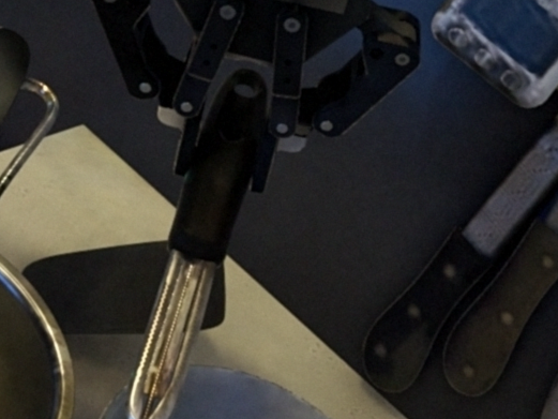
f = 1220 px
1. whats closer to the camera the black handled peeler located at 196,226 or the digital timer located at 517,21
the black handled peeler
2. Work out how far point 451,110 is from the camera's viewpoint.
73.2 centimetres
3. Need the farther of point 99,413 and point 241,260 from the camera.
point 241,260
